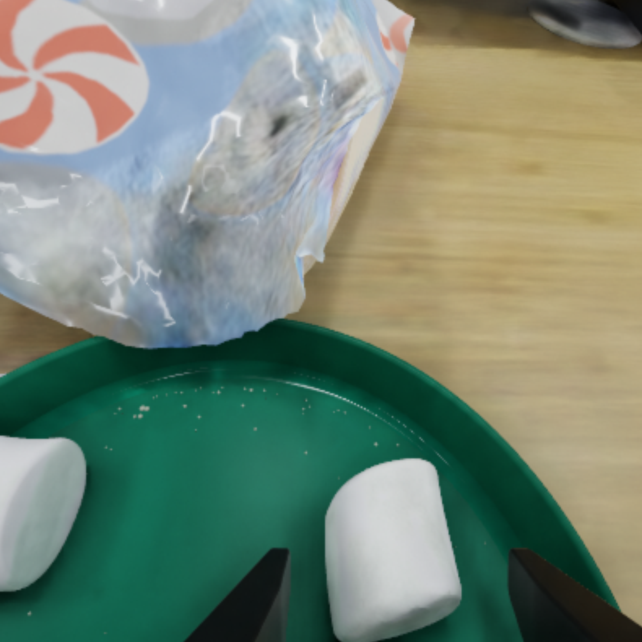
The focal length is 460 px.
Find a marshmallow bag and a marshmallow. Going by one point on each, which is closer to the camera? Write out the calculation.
Marshmallow bag: at (49, 153), depth: about 12.5 cm
Marshmallow: at (412, 582), depth: about 9.0 cm
Depths: 9.0 < 12.5
Closer: marshmallow
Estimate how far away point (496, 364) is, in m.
0.16
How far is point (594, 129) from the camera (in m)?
0.26
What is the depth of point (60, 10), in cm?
12.5
